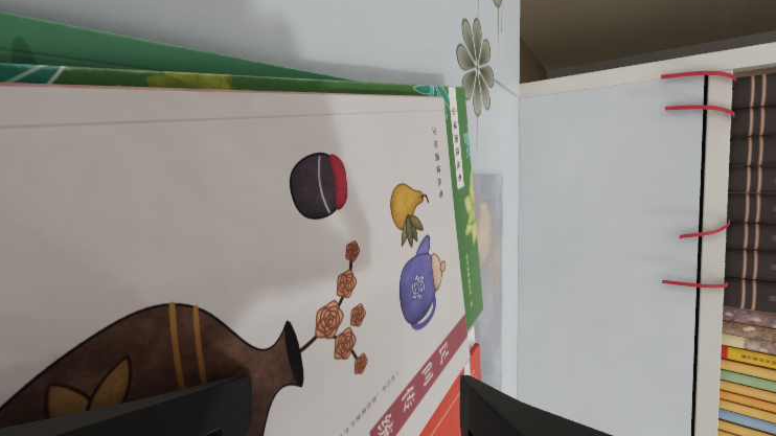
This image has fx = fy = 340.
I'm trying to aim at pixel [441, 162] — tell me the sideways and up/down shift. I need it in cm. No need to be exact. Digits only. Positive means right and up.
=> (+3, +7)
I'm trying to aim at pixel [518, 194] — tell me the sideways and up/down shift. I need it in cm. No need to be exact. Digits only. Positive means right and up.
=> (+14, +5)
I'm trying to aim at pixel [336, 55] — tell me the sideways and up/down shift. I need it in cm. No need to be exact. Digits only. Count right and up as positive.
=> (-2, +12)
